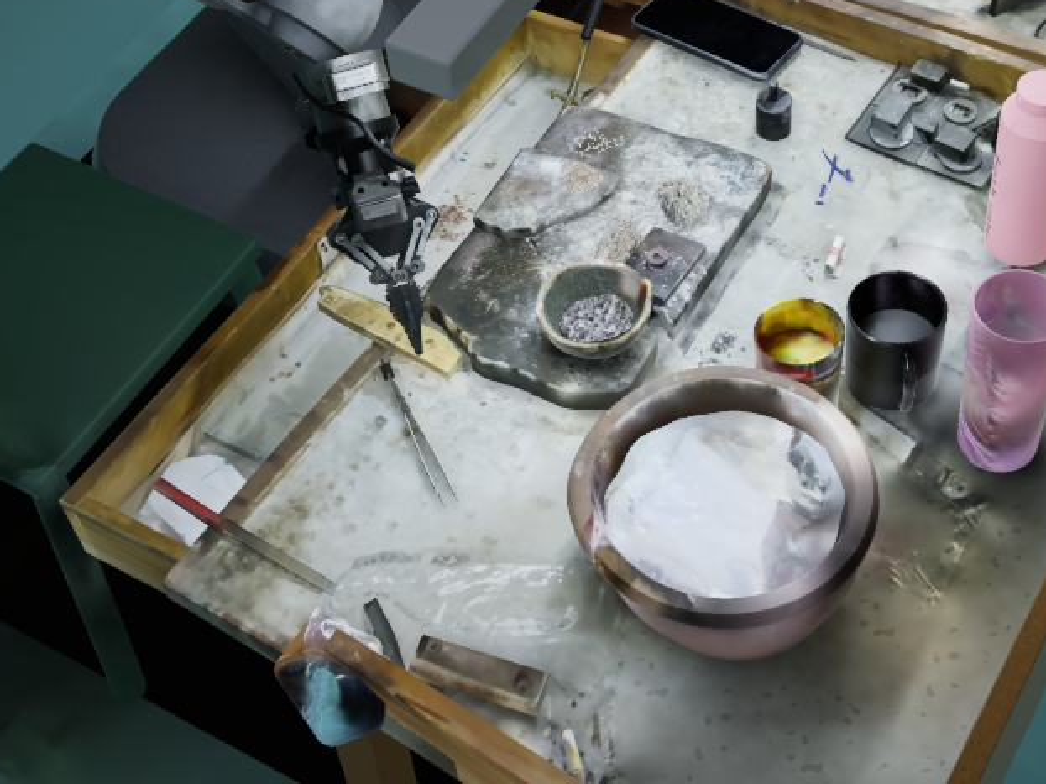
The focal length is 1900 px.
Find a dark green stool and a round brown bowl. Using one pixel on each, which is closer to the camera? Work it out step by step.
Dark green stool: pixel (29, 333), depth ≈ 211.5 cm
Round brown bowl: pixel (695, 529), depth ≈ 143.4 cm
Compare the depths: 143.4 < 211.5
Answer: round brown bowl
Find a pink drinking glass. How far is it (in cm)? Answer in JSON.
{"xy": [1028, 336], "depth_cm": 149.5}
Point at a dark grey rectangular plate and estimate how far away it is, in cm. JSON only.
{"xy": [900, 118], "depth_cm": 176.7}
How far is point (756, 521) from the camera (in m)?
1.436
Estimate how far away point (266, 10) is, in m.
1.532
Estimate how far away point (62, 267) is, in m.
2.176
